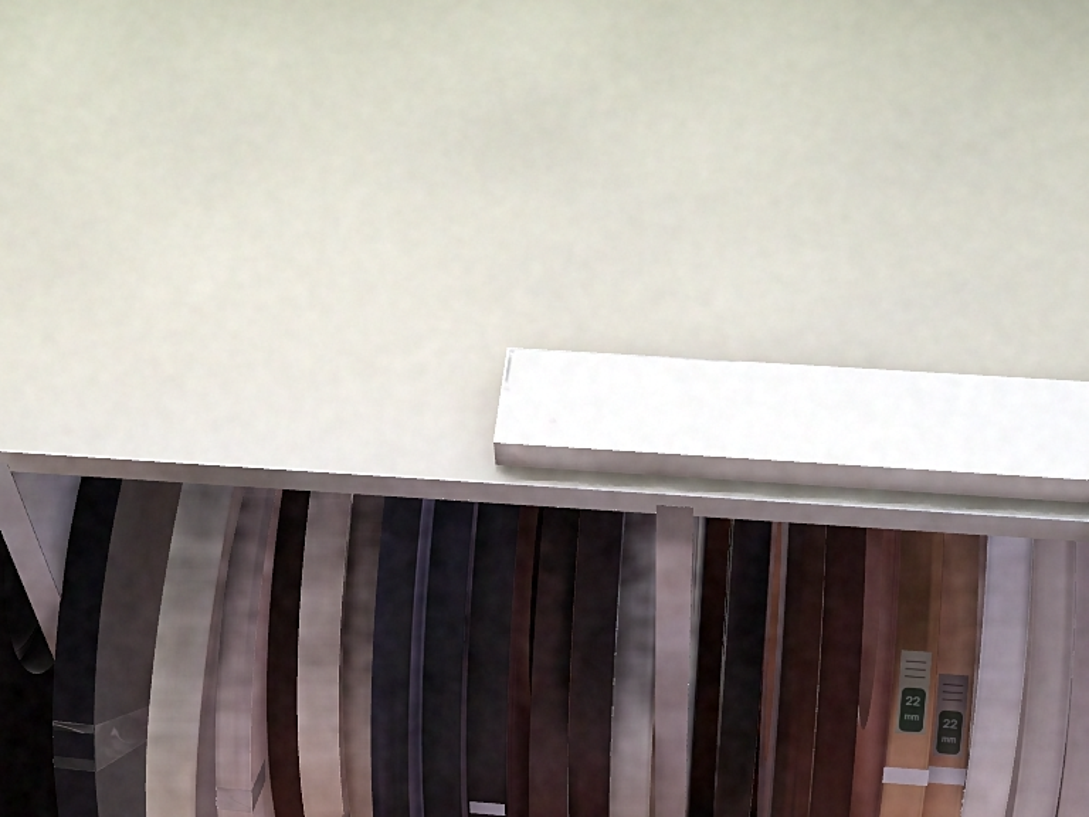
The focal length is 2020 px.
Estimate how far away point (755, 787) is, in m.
1.407
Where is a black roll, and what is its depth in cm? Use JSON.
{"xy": [738, 646], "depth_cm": 113.5}
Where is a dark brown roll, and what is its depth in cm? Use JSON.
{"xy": [584, 677], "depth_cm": 111.5}
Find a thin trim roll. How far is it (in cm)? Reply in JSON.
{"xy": [325, 579], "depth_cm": 110.8}
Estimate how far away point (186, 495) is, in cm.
109.9
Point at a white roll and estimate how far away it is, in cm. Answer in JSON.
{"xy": [991, 711], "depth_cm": 107.8}
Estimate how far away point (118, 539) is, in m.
1.104
